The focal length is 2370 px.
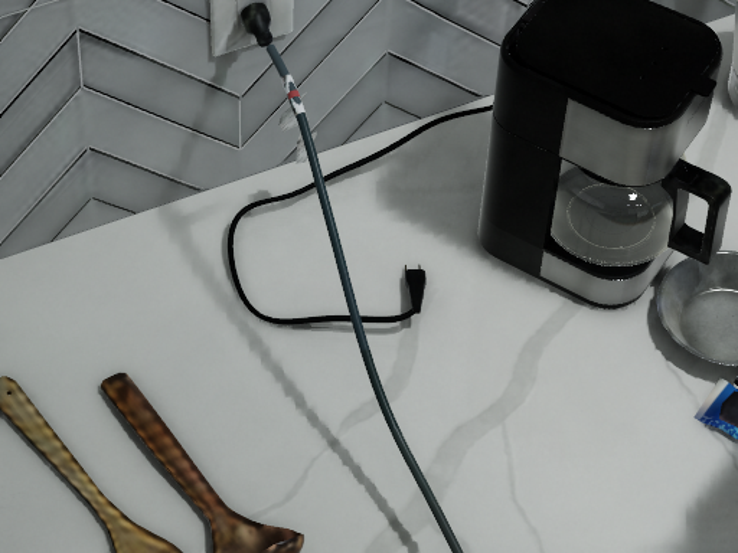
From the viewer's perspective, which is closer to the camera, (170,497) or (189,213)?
(170,497)

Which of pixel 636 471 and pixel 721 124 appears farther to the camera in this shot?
pixel 721 124

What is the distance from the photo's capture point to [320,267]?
217.0cm

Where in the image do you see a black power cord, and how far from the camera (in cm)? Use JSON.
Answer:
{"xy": [242, 297], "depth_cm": 213.7}

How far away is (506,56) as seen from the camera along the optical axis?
1.998 m

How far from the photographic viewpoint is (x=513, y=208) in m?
2.116

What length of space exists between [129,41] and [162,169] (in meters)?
0.177

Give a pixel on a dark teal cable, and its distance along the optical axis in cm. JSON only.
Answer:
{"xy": [332, 229], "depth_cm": 198.8}

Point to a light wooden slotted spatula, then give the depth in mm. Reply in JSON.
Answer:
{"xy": [68, 468], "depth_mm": 2010}

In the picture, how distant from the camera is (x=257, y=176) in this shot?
2239 mm

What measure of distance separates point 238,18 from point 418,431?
39.3 cm

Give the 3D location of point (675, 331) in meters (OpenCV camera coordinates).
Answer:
(0.274, 0.050, 2.115)

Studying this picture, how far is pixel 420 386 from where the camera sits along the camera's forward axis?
2.087 meters

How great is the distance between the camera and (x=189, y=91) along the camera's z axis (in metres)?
2.114

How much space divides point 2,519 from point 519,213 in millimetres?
530

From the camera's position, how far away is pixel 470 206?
2.223m

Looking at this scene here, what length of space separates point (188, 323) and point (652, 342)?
417mm

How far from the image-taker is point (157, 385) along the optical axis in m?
2.079

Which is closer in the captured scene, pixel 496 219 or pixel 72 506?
pixel 72 506

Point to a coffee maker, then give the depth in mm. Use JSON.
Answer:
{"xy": [561, 59], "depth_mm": 1993}

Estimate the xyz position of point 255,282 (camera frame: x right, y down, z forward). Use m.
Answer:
(-0.103, 0.006, 2.156)

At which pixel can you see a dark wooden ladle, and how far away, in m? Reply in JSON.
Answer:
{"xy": [232, 536], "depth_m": 1.973}
